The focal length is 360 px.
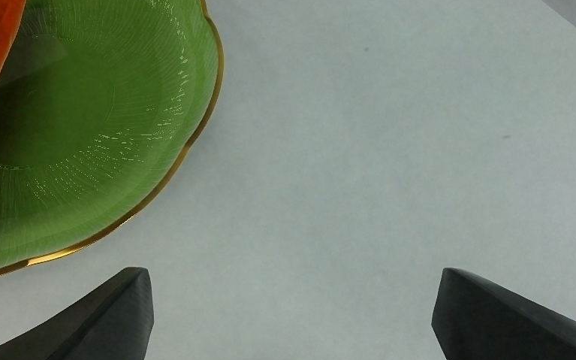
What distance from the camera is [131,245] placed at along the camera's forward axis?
0.198 meters

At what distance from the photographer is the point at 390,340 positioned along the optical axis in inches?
7.85

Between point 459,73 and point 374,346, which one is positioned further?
point 459,73

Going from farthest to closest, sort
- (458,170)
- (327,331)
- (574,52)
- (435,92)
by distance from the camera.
(574,52) → (435,92) → (458,170) → (327,331)

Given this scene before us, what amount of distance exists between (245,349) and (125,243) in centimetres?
8.9

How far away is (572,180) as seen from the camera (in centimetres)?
25.4

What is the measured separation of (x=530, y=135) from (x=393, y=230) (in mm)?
124

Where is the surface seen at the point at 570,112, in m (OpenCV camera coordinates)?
(0.197, -0.047, 0.276)

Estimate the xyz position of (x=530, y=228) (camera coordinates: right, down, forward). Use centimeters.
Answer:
(14.7, 3.0, 23.7)

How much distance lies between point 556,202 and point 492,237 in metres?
0.053

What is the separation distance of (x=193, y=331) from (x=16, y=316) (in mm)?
93

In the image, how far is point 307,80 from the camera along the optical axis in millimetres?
257

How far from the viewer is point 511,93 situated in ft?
0.905

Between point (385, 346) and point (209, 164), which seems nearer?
point (385, 346)

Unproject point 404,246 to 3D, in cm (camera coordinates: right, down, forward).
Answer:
(6.8, 4.0, 22.1)

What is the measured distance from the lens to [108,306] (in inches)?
2.96

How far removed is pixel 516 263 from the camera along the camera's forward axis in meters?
0.226

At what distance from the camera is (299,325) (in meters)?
0.195

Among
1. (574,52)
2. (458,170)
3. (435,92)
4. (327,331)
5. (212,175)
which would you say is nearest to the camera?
(327,331)

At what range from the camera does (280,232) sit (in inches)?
8.40

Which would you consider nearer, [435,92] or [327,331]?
[327,331]

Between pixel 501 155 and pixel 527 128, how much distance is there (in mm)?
32

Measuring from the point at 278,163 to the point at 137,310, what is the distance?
15.0 centimetres
